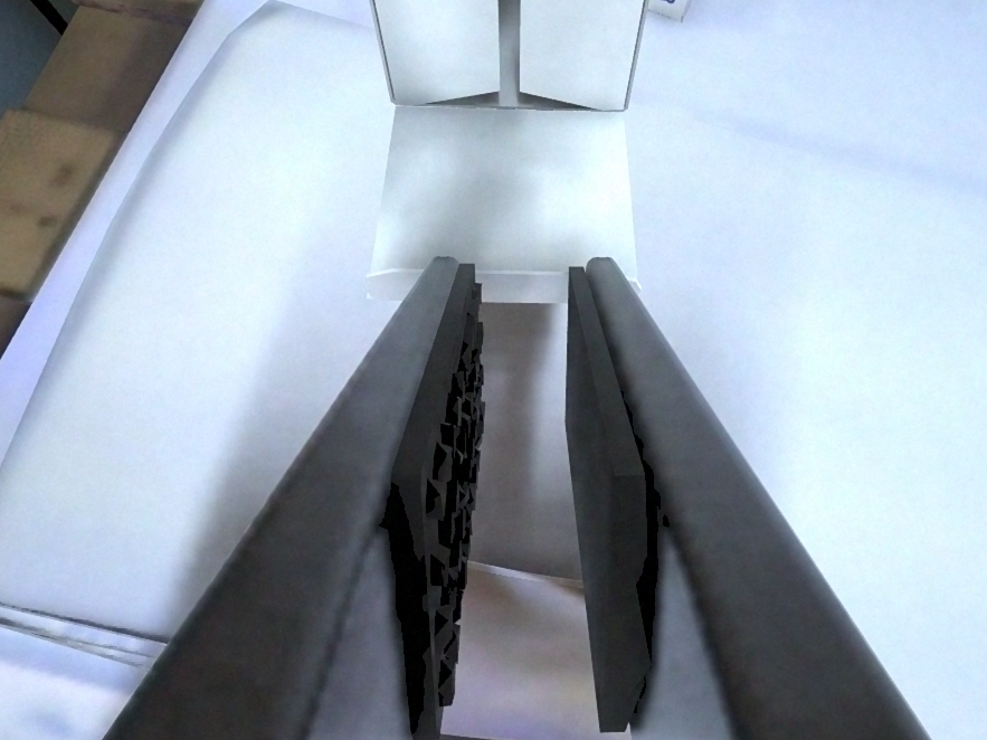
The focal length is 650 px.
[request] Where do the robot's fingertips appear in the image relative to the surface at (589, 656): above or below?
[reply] Above.
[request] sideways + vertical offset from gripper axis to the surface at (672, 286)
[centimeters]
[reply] Right by 5.7 cm, down by 4.3 cm.
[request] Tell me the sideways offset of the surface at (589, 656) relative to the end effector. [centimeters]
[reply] Right by 1.7 cm.
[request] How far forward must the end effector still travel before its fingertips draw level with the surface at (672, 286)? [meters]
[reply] 0.155 m.
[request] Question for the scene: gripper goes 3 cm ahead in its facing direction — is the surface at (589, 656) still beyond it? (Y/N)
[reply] Y.
